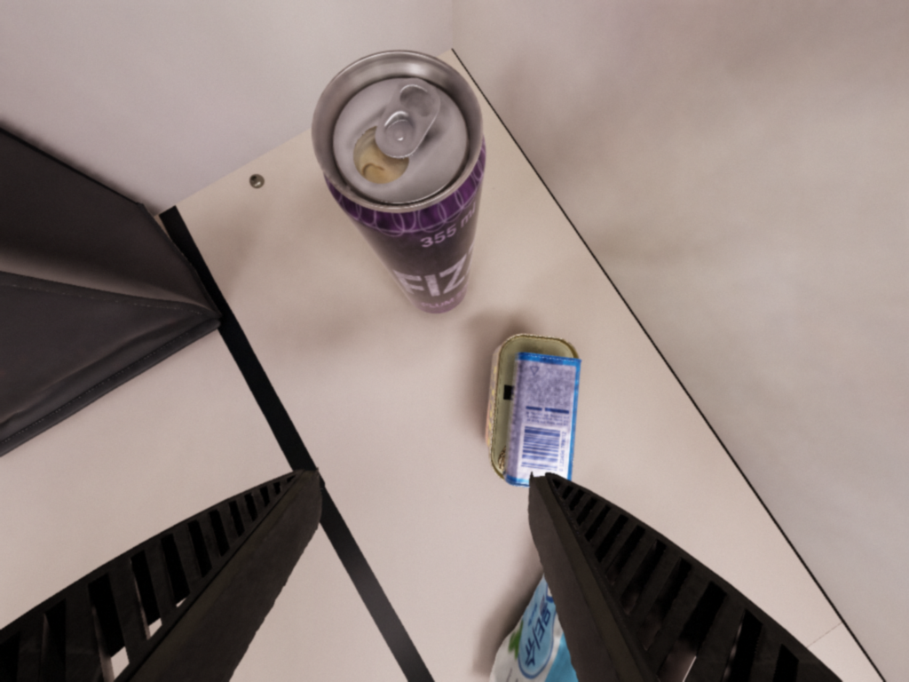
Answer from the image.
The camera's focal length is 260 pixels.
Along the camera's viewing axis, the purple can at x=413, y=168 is 0.08 m out.
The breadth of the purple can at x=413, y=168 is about 0.05 m.
